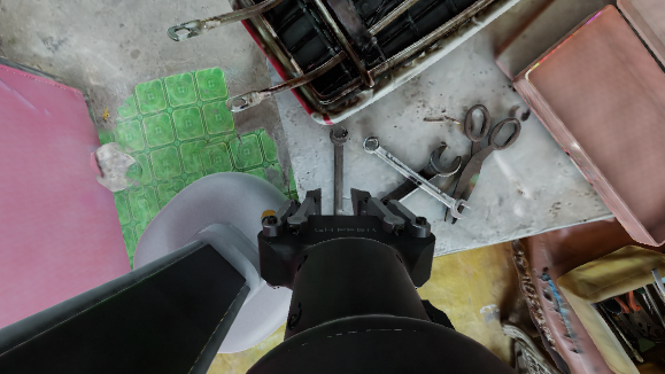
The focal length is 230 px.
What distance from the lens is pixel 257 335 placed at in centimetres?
74.8

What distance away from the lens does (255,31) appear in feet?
0.666

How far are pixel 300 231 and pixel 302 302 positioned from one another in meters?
0.051

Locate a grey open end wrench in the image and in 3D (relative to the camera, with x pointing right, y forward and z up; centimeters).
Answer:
(340, 140), at (0.7, 26.1, 5.2)

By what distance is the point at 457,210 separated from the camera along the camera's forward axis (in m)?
0.275

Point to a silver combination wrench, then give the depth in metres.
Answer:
[410, 176], 0.263 metres

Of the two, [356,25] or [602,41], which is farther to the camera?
[602,41]

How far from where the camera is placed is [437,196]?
265 millimetres

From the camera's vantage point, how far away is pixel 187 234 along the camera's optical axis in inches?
27.65

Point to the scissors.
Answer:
[473, 164]

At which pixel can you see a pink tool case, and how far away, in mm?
[629, 130], 276 mm

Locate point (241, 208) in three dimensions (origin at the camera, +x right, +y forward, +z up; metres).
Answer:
(-0.287, 0.706, -0.067)

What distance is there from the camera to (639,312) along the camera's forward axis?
0.594 meters

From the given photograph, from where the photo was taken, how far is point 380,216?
138 mm

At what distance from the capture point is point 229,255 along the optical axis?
2.092 feet

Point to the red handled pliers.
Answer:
(634, 314)

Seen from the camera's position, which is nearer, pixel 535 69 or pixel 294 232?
pixel 294 232

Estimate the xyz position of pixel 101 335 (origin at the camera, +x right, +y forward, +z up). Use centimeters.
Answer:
(-27.1, 26.1, -17.3)

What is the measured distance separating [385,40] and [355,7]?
40 millimetres

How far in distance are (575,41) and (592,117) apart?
86mm

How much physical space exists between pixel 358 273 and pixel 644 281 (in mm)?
786

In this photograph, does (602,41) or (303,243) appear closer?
(303,243)

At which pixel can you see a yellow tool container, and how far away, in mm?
(597,278), 544 mm
